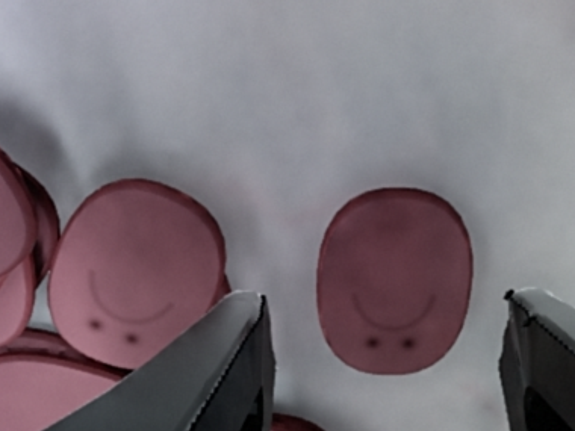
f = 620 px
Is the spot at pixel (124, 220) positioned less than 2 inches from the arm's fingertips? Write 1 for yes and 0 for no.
1
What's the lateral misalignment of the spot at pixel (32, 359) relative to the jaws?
6 centimeters to the left, roughly.
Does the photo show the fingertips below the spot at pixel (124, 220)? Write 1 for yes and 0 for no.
1.
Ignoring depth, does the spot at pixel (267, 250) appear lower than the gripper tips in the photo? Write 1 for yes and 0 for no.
0.
